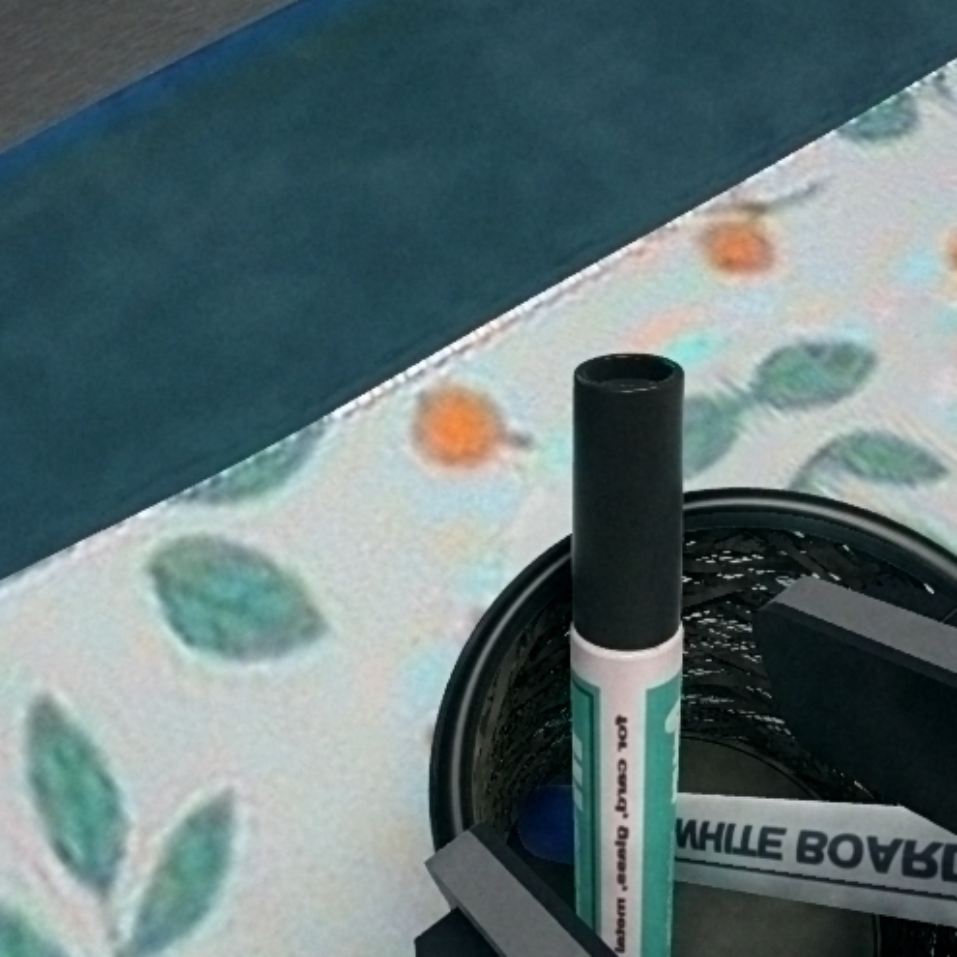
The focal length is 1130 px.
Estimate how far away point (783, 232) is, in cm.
31.9
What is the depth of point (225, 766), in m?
0.25
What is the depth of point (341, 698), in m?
0.25
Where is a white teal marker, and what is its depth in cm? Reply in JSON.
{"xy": [611, 731], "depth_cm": 16.1}
